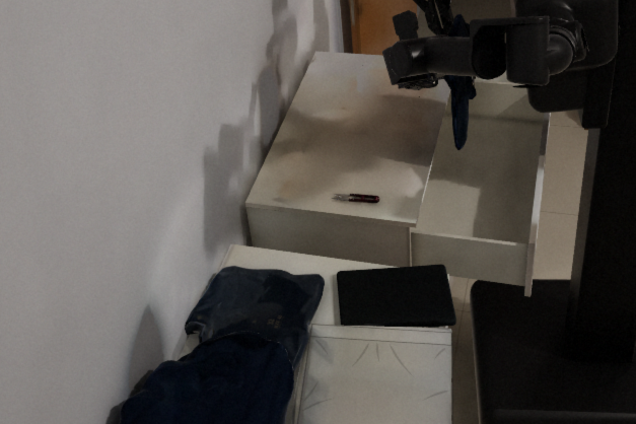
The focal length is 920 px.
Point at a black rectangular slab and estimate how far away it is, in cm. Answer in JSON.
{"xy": [430, 297], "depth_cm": 206.2}
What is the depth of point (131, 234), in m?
1.759
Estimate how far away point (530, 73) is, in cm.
167.3
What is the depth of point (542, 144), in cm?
240.0
